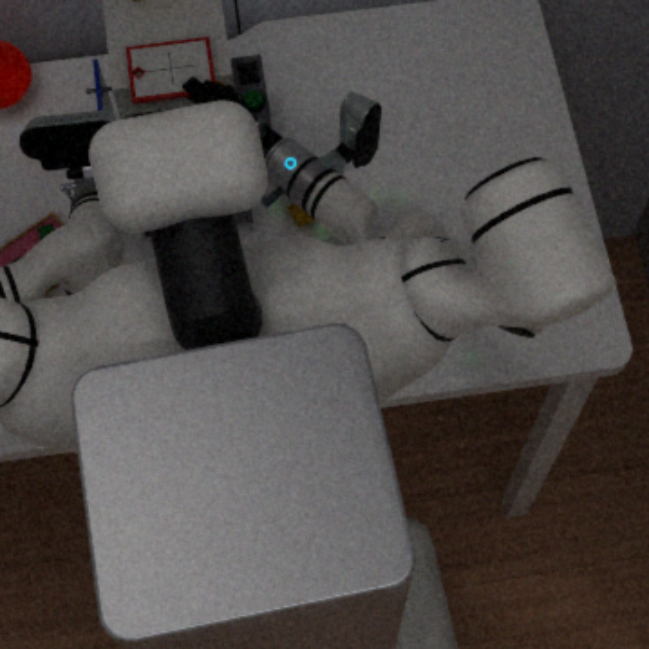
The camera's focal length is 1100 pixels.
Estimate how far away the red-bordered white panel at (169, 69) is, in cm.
129.4
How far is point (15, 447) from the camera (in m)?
1.320
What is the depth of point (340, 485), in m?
0.598
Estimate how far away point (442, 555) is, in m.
2.036
